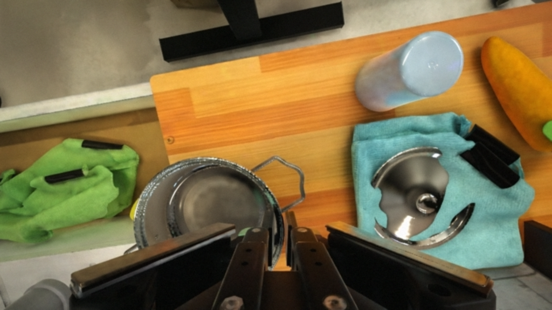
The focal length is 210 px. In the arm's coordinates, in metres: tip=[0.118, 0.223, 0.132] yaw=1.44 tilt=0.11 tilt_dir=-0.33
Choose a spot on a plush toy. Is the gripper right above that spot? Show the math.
Plush toy: pixel (511, 67)
Going straight down, the gripper lands at: (279, 196)
Error right in the picture ≈ 0.188 m
Error up in the picture ≈ 0.118 m
Picture right, in the arm's axes = (cos(yaw), sin(yaw)) = (cos(1.44), sin(1.44)) = (0.130, 0.991)
Picture up, in the arm's axes = (-sin(yaw), cos(yaw)) = (-0.991, 0.130)
Move = error right × picture right + error up × picture up = 0.188 × (0.130, 0.991) + 0.118 × (-0.991, 0.130) = (-0.092, 0.202) m
Goal = tip + move = (0.118, 0.223) + (-0.092, 0.202) = (0.026, 0.425) m
Length of the move = √((-0.092)² + 0.202²) = 0.222 m
Lined up (within 0.02 m)? 0.222 ≥ 0.02, so no
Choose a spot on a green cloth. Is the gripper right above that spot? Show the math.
Green cloth: pixel (77, 171)
Going straight down, the gripper lands at: (279, 196)
Error right in the picture ≈ -0.264 m
Error up in the picture ≈ 0.009 m
Picture right, in the arm's axes = (cos(yaw), sin(yaw)) = (cos(1.44), sin(1.44)) = (0.130, 0.991)
Picture up, in the arm's axes = (-sin(yaw), cos(yaw)) = (-0.991, 0.130)
Move = error right × picture right + error up × picture up = -0.264 × (0.130, 0.991) + 0.009 × (-0.991, 0.130) = (-0.043, -0.260) m
Goal = tip + move = (0.118, 0.223) + (-0.043, -0.260) = (0.075, -0.037) m
Length of the move = √((-0.043)² + (-0.260)²) = 0.264 m
Lined up (within 0.02 m)? 0.264 ≥ 0.02, so no
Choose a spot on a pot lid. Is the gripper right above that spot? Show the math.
Pot lid: pixel (406, 209)
Going straight down, the gripper lands at: (279, 196)
Error right in the picture ≈ 0.117 m
Error up in the picture ≈ -0.005 m
Picture right, in the arm's axes = (cos(yaw), sin(yaw)) = (cos(1.44), sin(1.44)) = (0.130, 0.991)
Picture up, in the arm's axes = (-sin(yaw), cos(yaw)) = (-0.991, 0.130)
Move = error right × picture right + error up × picture up = 0.117 × (0.130, 0.991) + (-0.005) × (-0.991, 0.130) = (0.020, 0.115) m
Goal = tip + move = (0.118, 0.223) + (0.020, 0.115) = (0.138, 0.338) m
Length of the move = √(0.020² + 0.115²) = 0.117 m
Lined up (within 0.02 m)? 0.117 ≥ 0.02, so no
